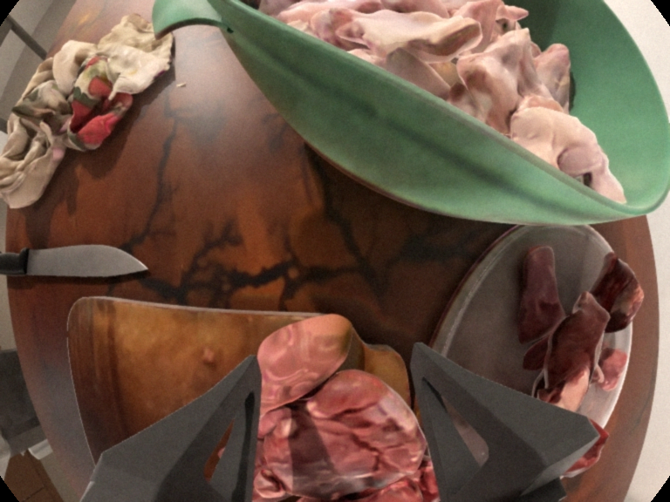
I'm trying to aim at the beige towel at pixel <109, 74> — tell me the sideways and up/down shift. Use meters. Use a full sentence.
Depth aside, aligning with the beige towel needs a move of 0.195m to the left and 0.172m up.
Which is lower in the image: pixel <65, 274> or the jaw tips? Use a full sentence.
In the image, the jaw tips appear lower than pixel <65, 274>.
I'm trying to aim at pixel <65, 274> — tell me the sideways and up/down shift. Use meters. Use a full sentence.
Depth aside, aligning with pixel <65, 274> needs a move of 0.223m to the left and 0.007m up.
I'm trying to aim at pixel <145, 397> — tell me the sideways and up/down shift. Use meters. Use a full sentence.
Depth aside, aligning with pixel <145, 397> needs a move of 0.126m to the left and 0.058m down.
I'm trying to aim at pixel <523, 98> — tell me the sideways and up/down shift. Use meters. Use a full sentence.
Depth aside, aligning with pixel <523, 98> needs a move of 0.105m to the right and 0.119m up.
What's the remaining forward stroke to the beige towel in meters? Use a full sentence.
Depth-wise, along the approach, the beige towel lies in front of the fingers by 0.128m.
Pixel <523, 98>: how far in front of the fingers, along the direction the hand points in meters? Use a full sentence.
Moving straight along its axis, the tool tip reaches the level of pixel <523, 98> after 0.046m.
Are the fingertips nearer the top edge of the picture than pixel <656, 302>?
No.
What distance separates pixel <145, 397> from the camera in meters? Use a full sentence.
In this image, the depth of pixel <145, 397> is roughly 0.137m.
